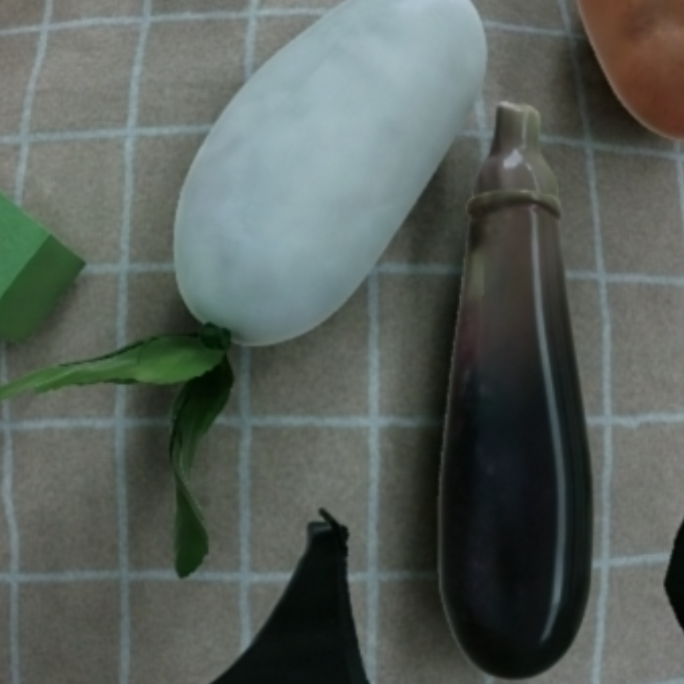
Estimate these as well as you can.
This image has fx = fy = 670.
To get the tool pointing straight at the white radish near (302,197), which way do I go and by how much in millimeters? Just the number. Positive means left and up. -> [+41, +60]
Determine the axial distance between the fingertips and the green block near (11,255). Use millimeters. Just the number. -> 70
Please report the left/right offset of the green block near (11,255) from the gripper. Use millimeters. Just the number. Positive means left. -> +121
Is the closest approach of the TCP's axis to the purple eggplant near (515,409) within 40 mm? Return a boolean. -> true
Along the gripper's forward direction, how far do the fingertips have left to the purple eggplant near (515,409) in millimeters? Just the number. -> 54
